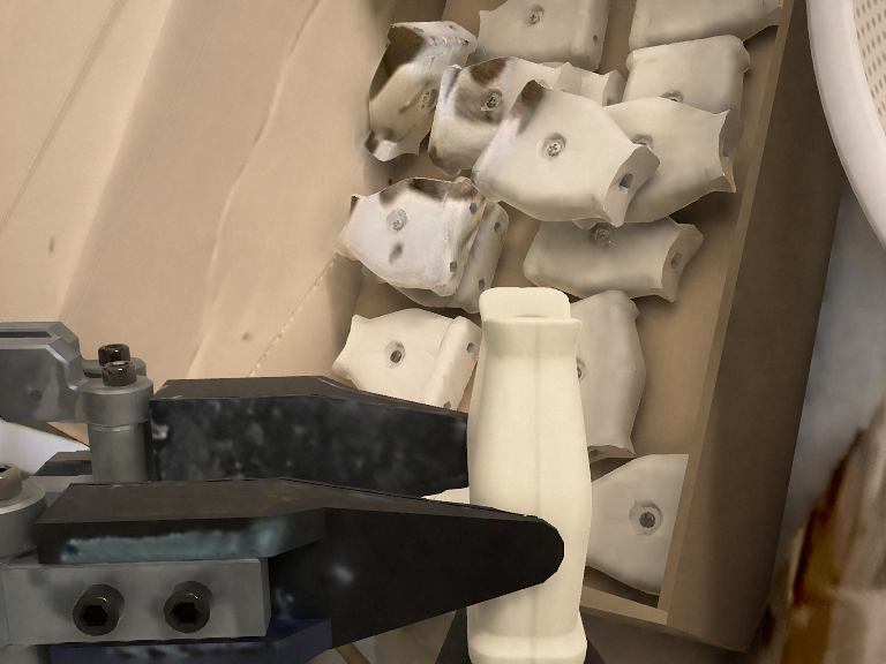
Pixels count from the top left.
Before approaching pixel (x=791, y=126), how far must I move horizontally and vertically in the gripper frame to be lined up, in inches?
Right by 2.8 in and up by 2.5 in

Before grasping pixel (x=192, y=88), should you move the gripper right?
No

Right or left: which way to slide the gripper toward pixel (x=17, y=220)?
Left

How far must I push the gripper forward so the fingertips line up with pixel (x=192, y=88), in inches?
6.2 in

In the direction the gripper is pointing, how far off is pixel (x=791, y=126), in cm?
9.7 cm

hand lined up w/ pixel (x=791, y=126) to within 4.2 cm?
No

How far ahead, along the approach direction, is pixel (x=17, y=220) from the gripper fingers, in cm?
13.4 cm

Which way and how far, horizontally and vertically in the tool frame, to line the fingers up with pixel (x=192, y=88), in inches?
Left by 3.3 in and up by 2.5 in

